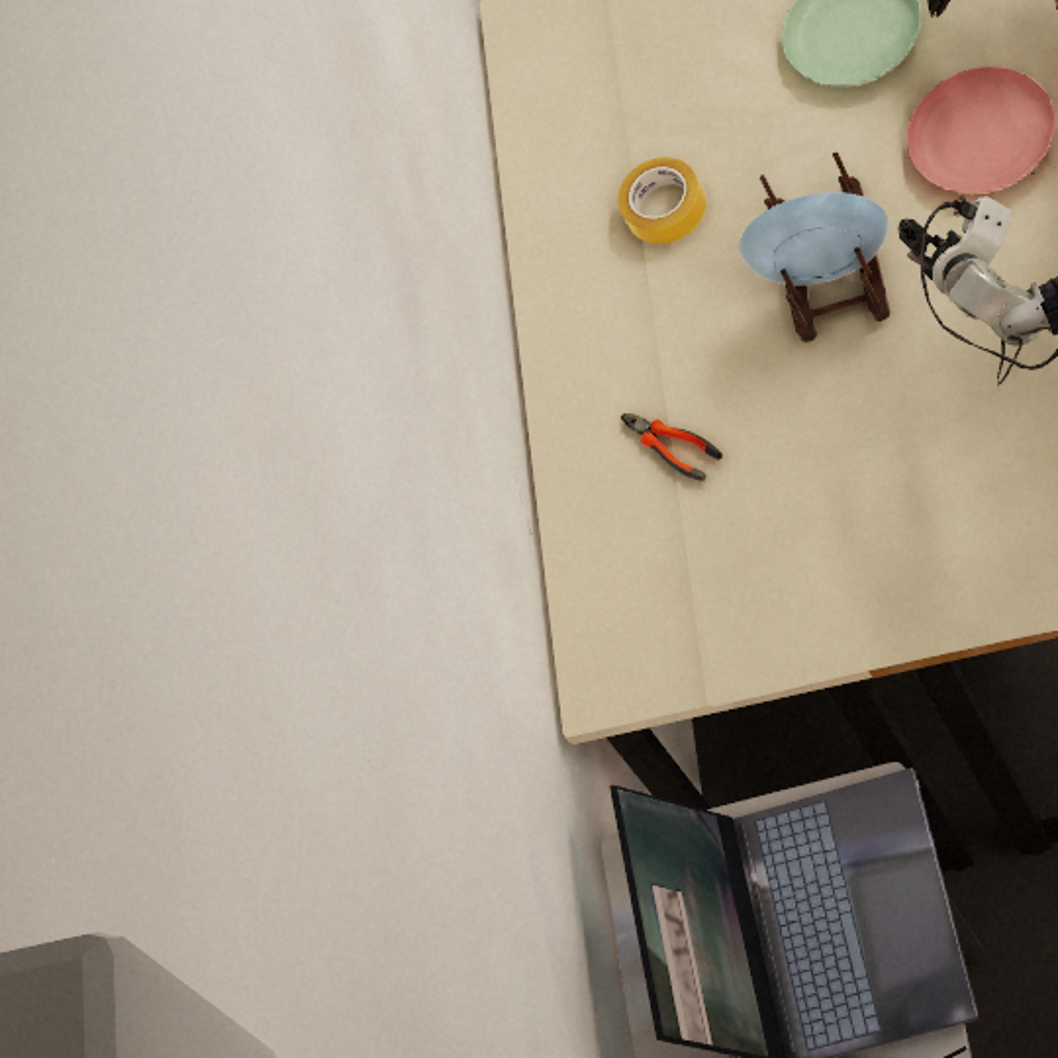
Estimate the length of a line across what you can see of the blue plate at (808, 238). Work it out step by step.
True span ≈ 19.1 cm
Edge pixels: (740, 257), (887, 221)
Span in pixels = √((887 - 740)² + (257 - 221)²) = 151 px
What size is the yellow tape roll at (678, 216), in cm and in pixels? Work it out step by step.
True span ≈ 11.8 cm
Edge pixels: (640, 164), (684, 236)
Span in pixels = √((684 - 640)² + (236 - 164)²) = 84 px
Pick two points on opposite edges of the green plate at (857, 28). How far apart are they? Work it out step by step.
True span ≈ 18.7 cm
Edge pixels: (783, 26), (920, 26)
Span in pixels = 920 - 783 = 137 px
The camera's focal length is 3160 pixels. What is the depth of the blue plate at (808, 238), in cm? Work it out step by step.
Distance from the camera = focal length × true span / span in pixels = 3160 × 19.1 / 151 = 399.7 cm
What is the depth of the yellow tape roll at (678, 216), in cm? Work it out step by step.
Distance from the camera = focal length × true span / span in pixels = 3160 × 11.8 / 84 = 443.9 cm
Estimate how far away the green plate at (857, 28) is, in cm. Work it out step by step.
Distance from the camera = focal length × true span / span in pixels = 3160 × 18.7 / 137 = 431.3 cm
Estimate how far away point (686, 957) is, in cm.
375.3
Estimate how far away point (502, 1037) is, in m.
3.460
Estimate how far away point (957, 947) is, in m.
3.770
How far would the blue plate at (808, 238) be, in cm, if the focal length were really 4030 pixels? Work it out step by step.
Distance from the camera = focal length × true span / span in pixels = 4030 × 19.1 / 151 = 509.8 cm
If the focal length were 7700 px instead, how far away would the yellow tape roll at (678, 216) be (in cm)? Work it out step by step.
Distance from the camera = focal length × true span / span in pixels = 7700 × 11.8 / 84 = 1081.7 cm
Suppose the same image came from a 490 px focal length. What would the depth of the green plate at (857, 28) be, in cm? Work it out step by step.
Distance from the camera = focal length × true span / span in pixels = 490 × 18.7 / 137 = 66.9 cm
